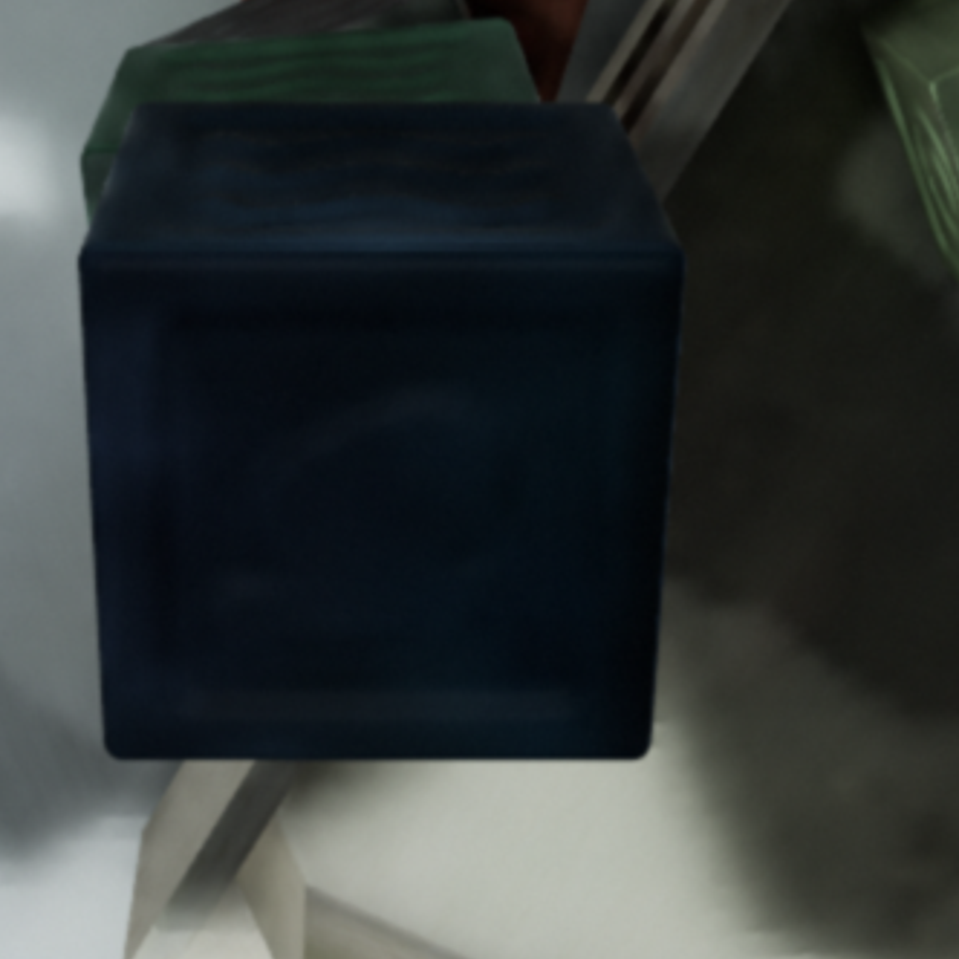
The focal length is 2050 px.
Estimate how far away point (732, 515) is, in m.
0.420
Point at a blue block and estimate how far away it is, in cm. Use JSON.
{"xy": [281, 400], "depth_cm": 18.4}
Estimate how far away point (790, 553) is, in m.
0.424
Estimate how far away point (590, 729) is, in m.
0.197
